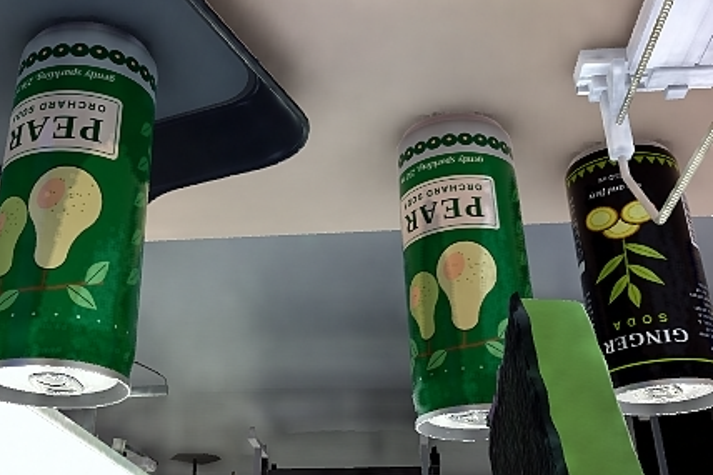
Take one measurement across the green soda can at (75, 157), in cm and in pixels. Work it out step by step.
True span ≈ 13.7 cm
Edge pixels: (47, 408), (91, 22)
Span in the image = √((91 - 47)² + (408 - 22)²) = 388 px
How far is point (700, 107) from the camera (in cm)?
39.8
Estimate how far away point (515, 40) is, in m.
0.356
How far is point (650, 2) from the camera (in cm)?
32.3
